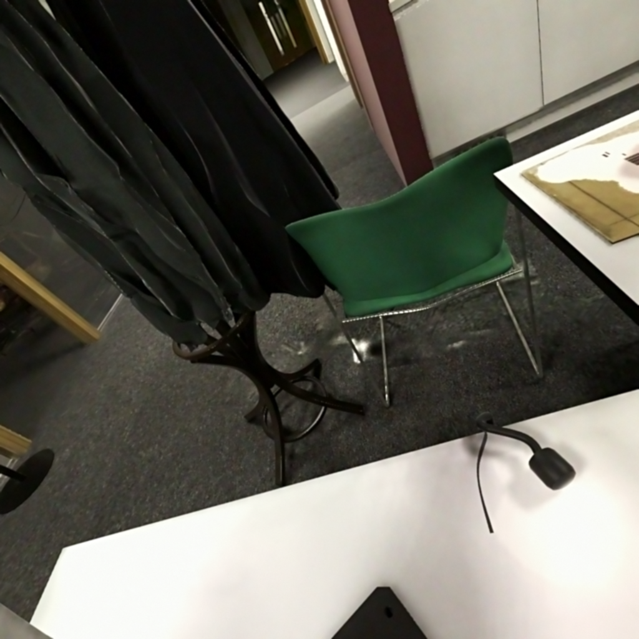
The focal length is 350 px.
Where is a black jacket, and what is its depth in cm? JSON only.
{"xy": [185, 251], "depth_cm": 62.9}
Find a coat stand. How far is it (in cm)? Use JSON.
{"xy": [238, 353], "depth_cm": 111.1}
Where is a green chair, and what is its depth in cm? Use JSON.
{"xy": [372, 263], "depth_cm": 78.6}
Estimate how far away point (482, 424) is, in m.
0.268
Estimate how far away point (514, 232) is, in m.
1.539
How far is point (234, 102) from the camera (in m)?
0.729
